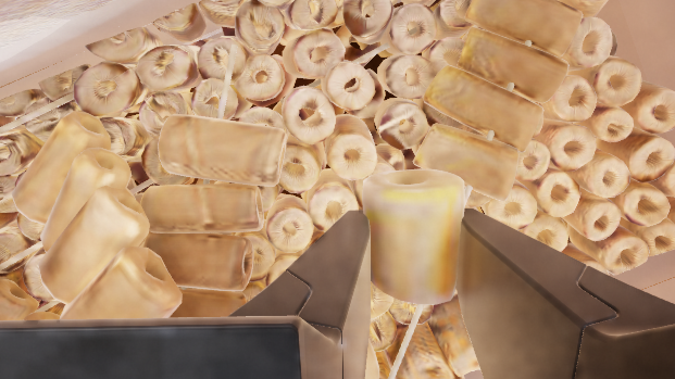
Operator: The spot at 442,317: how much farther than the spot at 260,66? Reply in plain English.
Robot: Around 33 mm, I think.
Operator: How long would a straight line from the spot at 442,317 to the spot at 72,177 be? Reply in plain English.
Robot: Roughly 157 mm in a straight line.
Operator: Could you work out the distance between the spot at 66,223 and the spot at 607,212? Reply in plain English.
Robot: They're about 213 mm apart.
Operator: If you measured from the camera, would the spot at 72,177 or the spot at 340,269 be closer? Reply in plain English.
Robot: The spot at 340,269, I think.
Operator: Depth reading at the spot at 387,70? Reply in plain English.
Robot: Somewhere near 225 mm.
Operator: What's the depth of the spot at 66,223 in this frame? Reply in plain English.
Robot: Maybe 177 mm.
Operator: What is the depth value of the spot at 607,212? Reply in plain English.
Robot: It's about 234 mm away.
